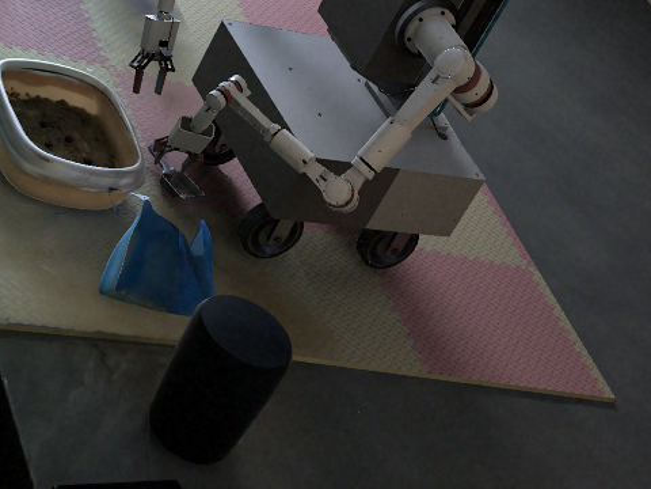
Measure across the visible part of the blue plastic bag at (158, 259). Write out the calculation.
Actual size ≈ 25.6 cm
Edge pixels: (118, 243), (214, 283)
Size in the image = √((214 − 118)² + (283 − 243)²) = 104 px
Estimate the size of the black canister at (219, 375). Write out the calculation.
Actual size ≈ 36.0 cm
Edge pixels: (173, 453), (261, 307)
Size in the image = √((261 − 173)² + (453 − 307)²) = 170 px
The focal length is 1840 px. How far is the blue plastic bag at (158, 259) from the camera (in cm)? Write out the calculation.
Distance = focal length × actual size / size in the image = 1840 × 25.6 / 104 = 452.9 cm
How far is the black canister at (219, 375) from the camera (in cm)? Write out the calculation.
Distance = focal length × actual size / size in the image = 1840 × 36.0 / 170 = 389.6 cm
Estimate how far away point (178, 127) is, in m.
4.275
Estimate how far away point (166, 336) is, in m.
4.196
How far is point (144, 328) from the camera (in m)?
4.182
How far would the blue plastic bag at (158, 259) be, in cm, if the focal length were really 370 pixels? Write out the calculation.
Distance = focal length × actual size / size in the image = 370 × 25.6 / 104 = 91.1 cm
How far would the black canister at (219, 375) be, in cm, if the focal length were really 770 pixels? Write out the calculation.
Distance = focal length × actual size / size in the image = 770 × 36.0 / 170 = 163.1 cm
